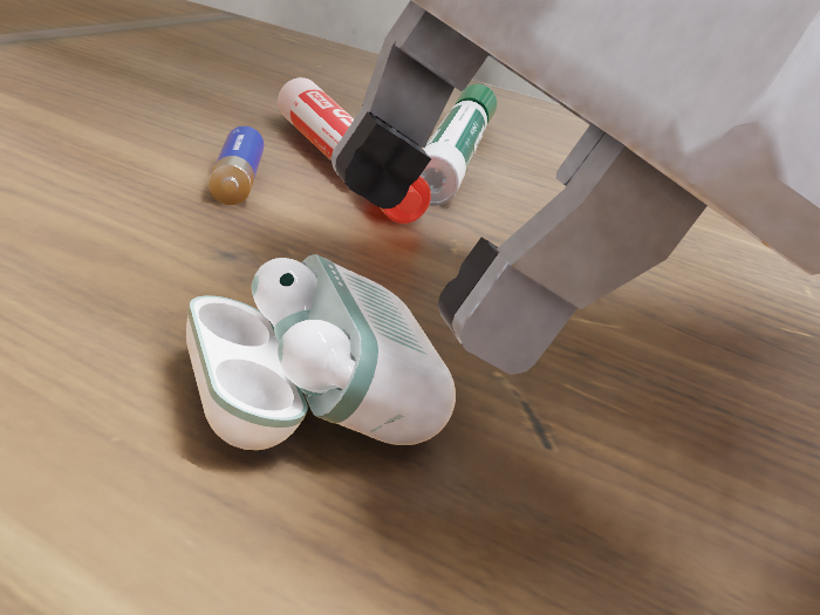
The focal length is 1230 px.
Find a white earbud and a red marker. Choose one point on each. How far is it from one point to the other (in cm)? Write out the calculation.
White earbud: pixel (292, 279), depth ≈ 28.3 cm
Red marker: pixel (298, 108), depth ≈ 47.7 cm
Offset across the image ≈ 7.6 cm
Depth offset = 47.7 − 28.3 = 19.4 cm
Straight-line distance = √(offset across the image² + depth offset²) = √(7.6² + 19.4²) = 20.8 cm
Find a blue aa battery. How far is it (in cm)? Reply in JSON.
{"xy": [247, 141], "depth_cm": 42.6}
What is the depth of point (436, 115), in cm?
31.9
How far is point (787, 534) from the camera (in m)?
0.255
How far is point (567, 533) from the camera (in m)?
0.247
